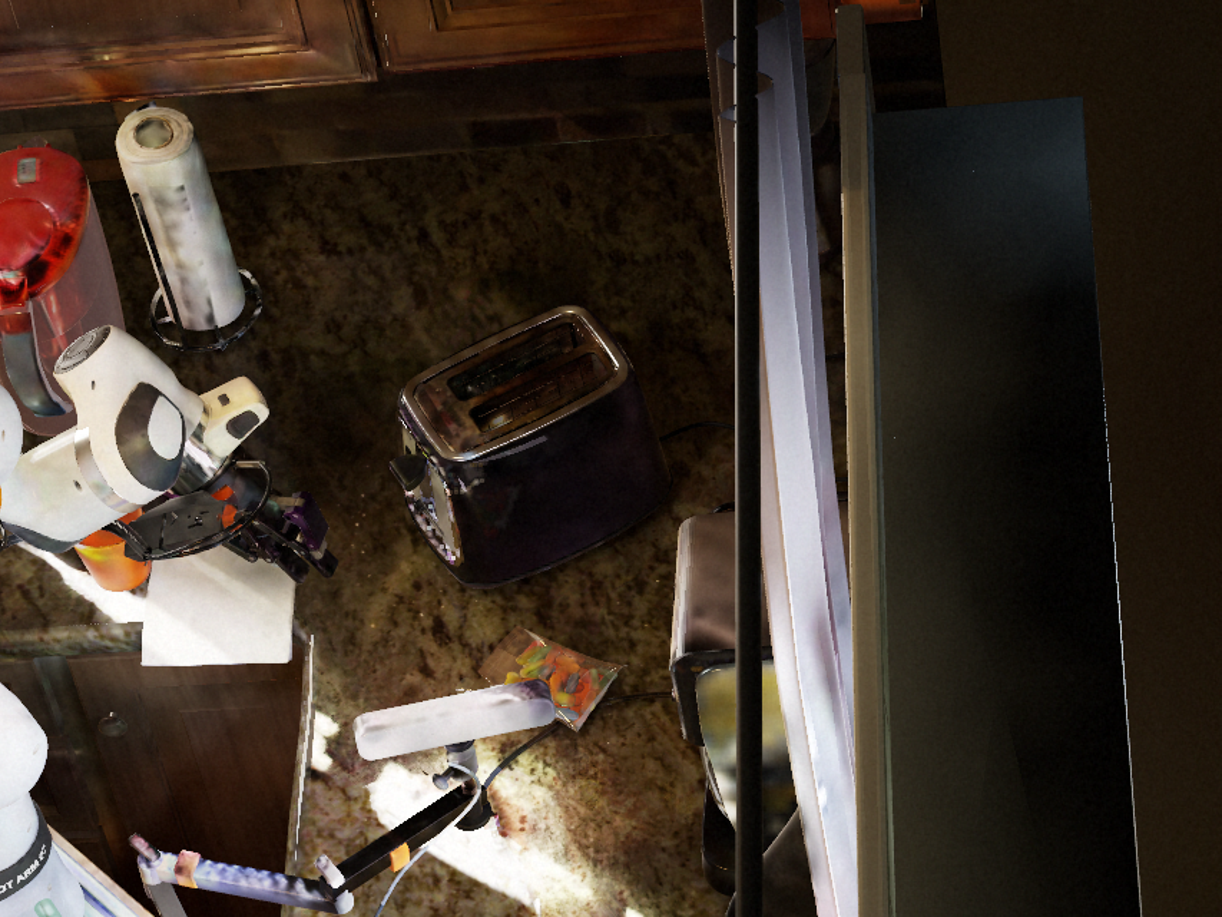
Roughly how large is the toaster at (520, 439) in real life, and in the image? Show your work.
Real size ~ 23.7 cm
Endpoints: (477, 341), (574, 558)
Size in the image = sqrt((574 - 477)**2 + (558 - 341)**2) = 238 px
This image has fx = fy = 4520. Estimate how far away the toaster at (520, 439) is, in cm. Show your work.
Depth = focal length * real size / size in the image = 4520 * 23.7 / 238 = 450.1 cm
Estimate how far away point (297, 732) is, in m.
4.68
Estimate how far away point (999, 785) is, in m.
2.77
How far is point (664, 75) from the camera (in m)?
4.79
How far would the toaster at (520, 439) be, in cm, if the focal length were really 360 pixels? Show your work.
Depth = focal length * real size / size in the image = 360 * 23.7 / 238 = 35.8 cm
